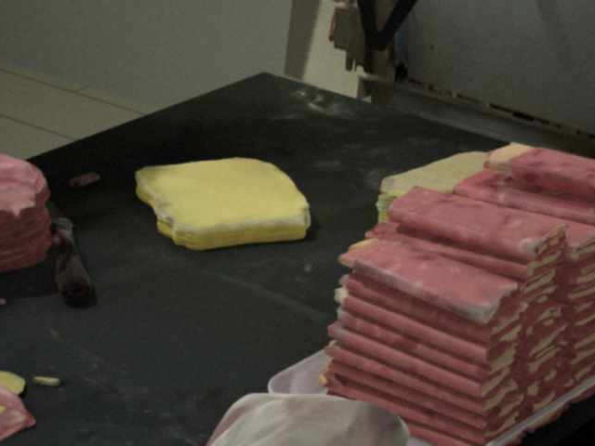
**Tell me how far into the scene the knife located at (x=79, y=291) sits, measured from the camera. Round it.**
About 1.7 m from the camera.

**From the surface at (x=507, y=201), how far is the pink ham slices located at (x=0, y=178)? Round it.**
The distance is about 0.4 m.

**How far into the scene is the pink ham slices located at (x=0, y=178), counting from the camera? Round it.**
Around 1.8 m.

